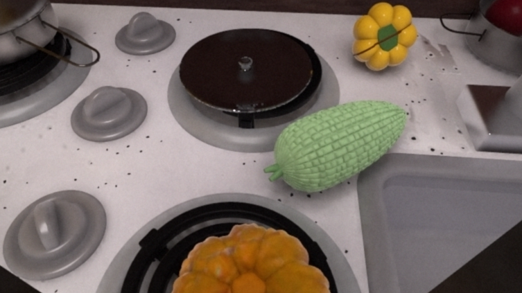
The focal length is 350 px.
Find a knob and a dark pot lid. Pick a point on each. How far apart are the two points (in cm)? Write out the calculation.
Knob: pixel (109, 106), depth: about 24.1 cm
Dark pot lid: pixel (232, 61), depth: about 25.3 cm
Offset in the image plane: about 9.1 cm
Depth offset = 25.3 - 24.1 = 1.2 cm
Distance = sqrt(offset in the image plane^2 + depth offset^2) = sqrt(9.1^2 + 1.2^2) = 9.2 cm
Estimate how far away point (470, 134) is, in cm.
23.4
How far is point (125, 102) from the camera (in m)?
0.246
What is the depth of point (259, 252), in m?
0.120
